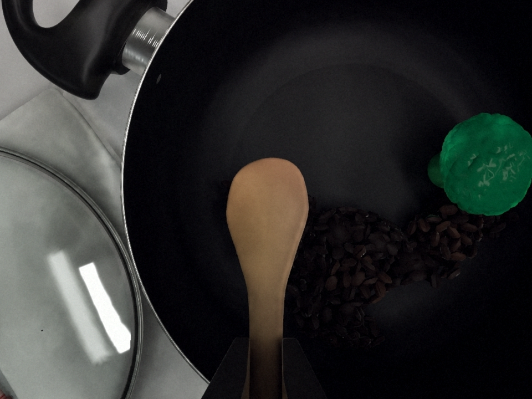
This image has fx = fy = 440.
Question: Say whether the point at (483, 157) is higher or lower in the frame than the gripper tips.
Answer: Higher

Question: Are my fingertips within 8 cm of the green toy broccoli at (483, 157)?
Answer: No

